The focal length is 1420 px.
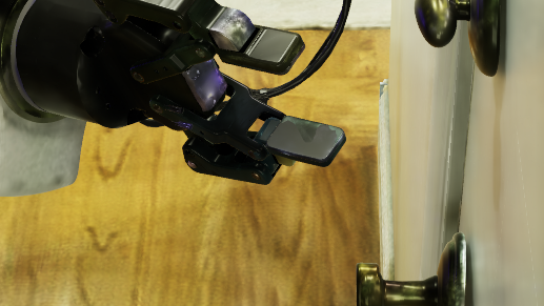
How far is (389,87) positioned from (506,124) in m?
1.358

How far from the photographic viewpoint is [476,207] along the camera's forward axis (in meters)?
0.713

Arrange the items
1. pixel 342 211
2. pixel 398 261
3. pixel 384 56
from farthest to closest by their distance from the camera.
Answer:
pixel 384 56
pixel 342 211
pixel 398 261

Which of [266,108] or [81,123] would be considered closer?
[266,108]

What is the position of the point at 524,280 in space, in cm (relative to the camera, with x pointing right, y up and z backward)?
(9.4, -4.7, -52.7)

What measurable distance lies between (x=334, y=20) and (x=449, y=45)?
1566 millimetres

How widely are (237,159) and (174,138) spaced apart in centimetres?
137.6

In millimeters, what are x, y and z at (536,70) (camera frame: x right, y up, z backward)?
(93, 29, -498)

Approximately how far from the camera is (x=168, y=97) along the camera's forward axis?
0.741 m

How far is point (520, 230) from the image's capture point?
540 millimetres

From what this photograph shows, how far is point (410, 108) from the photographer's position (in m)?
1.348

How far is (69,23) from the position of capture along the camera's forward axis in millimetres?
737

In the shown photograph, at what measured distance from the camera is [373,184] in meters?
2.058

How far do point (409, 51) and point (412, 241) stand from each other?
185 millimetres

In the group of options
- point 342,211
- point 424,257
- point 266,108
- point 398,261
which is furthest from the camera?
point 342,211

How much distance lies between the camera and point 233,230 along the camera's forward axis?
2.007m

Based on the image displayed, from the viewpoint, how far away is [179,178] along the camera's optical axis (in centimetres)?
207.9

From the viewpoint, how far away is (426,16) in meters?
0.605

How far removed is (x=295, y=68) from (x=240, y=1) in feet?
0.588

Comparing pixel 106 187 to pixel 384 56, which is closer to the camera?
pixel 106 187

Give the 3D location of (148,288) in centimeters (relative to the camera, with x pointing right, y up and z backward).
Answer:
(-16.8, -18.5, -194.1)

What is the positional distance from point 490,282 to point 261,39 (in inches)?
6.15

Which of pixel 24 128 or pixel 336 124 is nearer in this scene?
pixel 24 128
